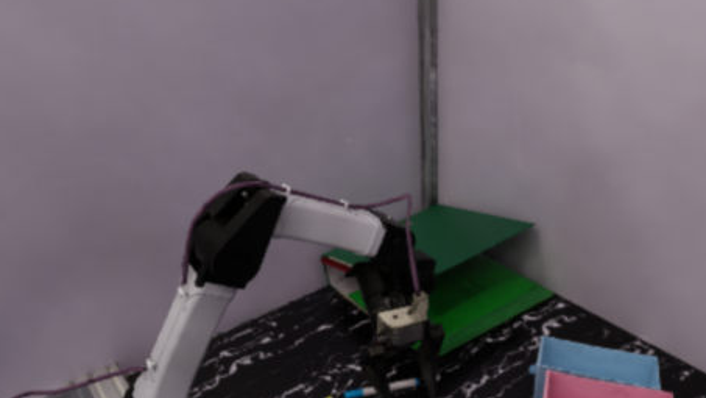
Operator: the pink container at pixel [571, 395] or the spot at pixel [282, 119] nearer to camera
Answer in a sentence.
Robot: The pink container at pixel [571, 395] is closer to the camera.
Operator: Depth to the spot at pixel [257, 135], please. Tell me briefly.
Robot: Around 112.4 cm.
Operator: Which is farther from the spot the photo was taken from, the spot at pixel [91, 389] or the spot at pixel [420, 139]? Answer in a sentence.
Robot: The spot at pixel [420, 139] is the farther one.
Operator: So is the spot at pixel [91, 111] further from the camera than 210 cm, would you say? (yes/no)
Robot: No.
